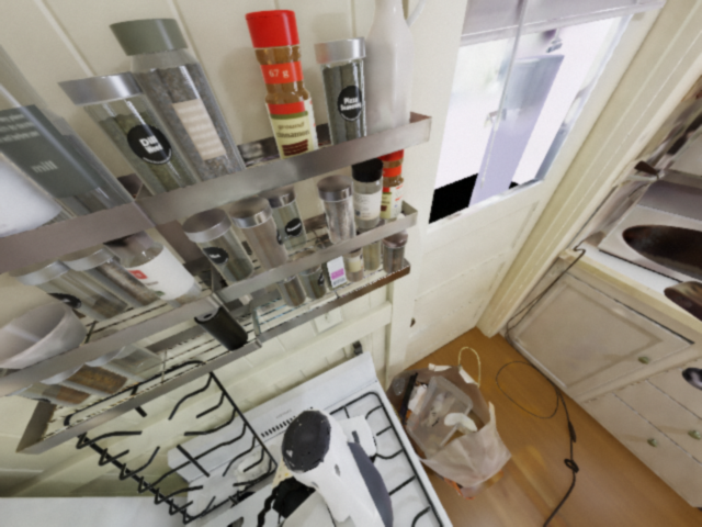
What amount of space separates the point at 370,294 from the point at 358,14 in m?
0.502

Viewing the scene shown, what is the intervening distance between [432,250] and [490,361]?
1317 mm

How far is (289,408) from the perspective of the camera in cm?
65.7

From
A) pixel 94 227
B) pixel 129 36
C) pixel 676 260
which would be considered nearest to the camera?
pixel 129 36

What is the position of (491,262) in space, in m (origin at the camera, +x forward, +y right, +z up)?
(1.148, 0.730, 0.003)

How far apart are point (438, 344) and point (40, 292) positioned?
1.796 m

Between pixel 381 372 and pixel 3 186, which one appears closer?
pixel 3 186

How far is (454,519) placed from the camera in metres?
1.118

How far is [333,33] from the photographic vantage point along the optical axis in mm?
241

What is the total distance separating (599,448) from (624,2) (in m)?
1.958

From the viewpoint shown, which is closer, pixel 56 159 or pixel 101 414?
pixel 56 159

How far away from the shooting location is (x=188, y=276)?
273mm

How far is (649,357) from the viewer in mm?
986

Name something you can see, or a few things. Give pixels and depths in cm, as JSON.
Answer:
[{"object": "spice bottle", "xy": [194, 97], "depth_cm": 17.3}, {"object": "drawer", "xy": [660, 450], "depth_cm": 108.8}, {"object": "cupboard door", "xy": [593, 332], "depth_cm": 115.1}, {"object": "dill jar", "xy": [154, 161], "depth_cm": 18.7}]

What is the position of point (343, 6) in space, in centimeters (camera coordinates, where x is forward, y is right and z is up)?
(23.1, -0.7, 26.9)

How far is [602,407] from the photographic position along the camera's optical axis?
1.255 metres

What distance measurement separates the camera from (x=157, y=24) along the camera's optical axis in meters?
0.147

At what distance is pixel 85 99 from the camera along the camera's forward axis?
0.151m
